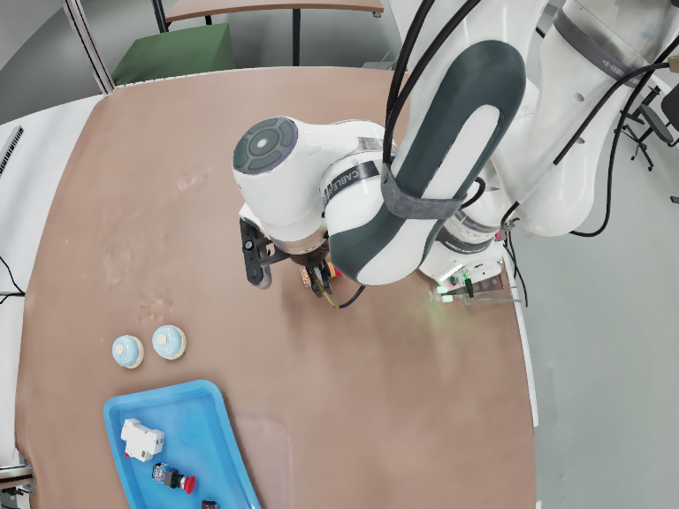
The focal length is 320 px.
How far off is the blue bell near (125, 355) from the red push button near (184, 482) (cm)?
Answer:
Around 26.2 cm.
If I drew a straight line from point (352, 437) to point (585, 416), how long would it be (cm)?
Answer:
Around 161.3 cm.
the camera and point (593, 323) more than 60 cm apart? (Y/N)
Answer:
Y.
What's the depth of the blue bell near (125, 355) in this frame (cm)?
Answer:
Around 48.8 cm.
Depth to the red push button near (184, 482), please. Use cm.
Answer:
Around 41.2 cm.
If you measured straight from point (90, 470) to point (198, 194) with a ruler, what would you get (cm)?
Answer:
Around 68.2 cm.
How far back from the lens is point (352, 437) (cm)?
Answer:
Around 51.2 cm.
